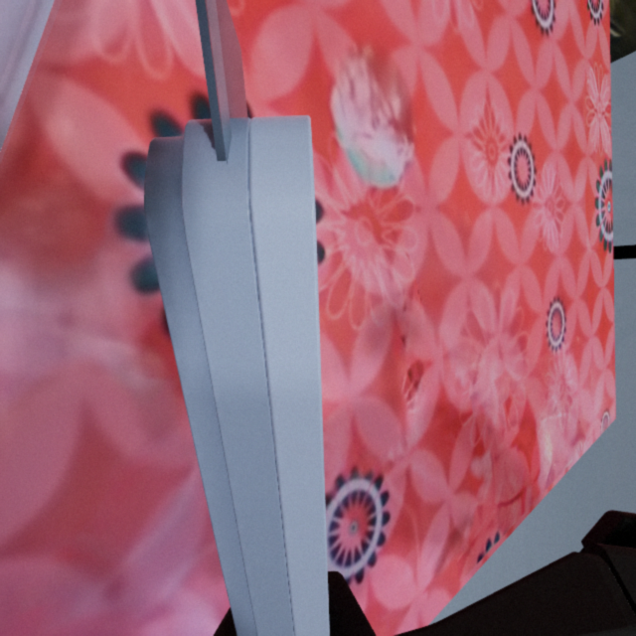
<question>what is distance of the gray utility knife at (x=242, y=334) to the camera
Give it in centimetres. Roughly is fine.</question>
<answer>The gray utility knife at (x=242, y=334) sits about 3 centimetres away.</answer>
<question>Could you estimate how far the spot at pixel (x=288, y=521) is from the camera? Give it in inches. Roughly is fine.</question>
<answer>2 inches.</answer>
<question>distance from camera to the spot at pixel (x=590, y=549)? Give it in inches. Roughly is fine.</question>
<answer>Looks like 5 inches.</answer>
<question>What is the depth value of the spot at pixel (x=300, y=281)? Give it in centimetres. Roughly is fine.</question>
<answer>I'd estimate 3 centimetres.</answer>
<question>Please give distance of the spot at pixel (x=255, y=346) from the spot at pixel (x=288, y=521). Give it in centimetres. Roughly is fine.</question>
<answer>About 2 centimetres apart.</answer>
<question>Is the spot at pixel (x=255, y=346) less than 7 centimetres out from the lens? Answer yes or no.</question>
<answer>Yes</answer>
